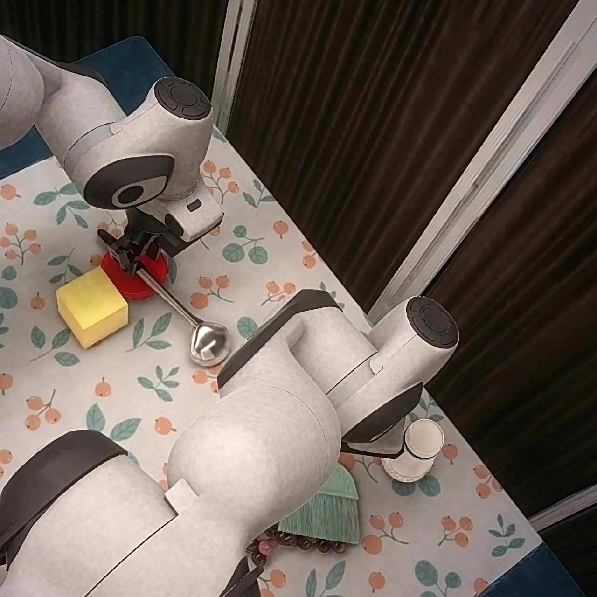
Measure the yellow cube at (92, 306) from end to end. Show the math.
Real size ~ 9.6 cm
Endpoints: (75, 278), (109, 334)
Size in pixels = sqrt((109 - 75)**2 + (334 - 278)**2) = 66 px
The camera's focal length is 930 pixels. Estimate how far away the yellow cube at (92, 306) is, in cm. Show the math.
Distance from the camera = focal length * real size / size in pixels = 930 * 9.6 / 66 = 135.3 cm
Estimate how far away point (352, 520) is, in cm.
125.6
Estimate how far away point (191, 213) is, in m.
1.167
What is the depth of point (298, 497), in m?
0.716
